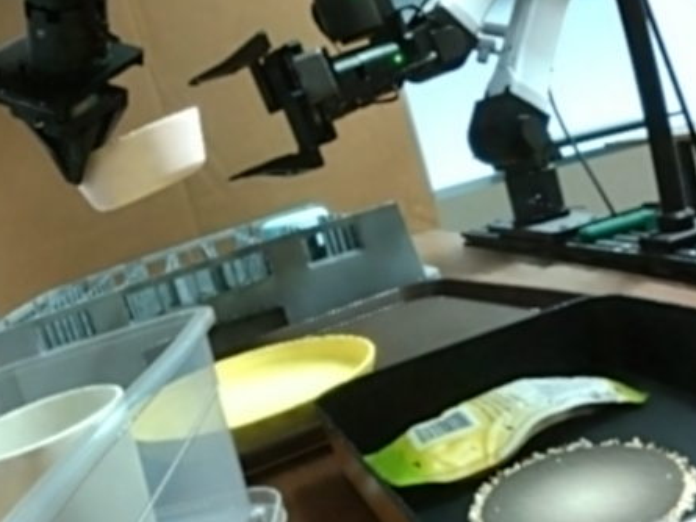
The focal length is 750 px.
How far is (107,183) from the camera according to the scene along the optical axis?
0.554 m

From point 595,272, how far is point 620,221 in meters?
0.077

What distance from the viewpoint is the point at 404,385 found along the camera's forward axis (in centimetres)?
38.7

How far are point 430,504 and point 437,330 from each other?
0.971 feet

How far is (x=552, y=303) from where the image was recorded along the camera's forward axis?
55.7cm

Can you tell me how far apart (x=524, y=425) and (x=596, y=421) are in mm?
46

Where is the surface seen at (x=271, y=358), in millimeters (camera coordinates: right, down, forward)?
(-62, 78, 595)

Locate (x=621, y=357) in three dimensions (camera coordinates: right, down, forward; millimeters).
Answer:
(156, 52, 404)

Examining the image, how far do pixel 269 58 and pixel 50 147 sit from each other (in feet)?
0.796

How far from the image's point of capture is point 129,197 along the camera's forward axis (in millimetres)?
561

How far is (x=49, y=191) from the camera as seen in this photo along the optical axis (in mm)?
1228

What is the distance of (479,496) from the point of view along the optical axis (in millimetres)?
294

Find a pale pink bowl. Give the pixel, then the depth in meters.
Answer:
[172, 136], 0.560 meters

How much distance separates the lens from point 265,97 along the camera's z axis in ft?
2.365

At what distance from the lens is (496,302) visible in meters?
0.632
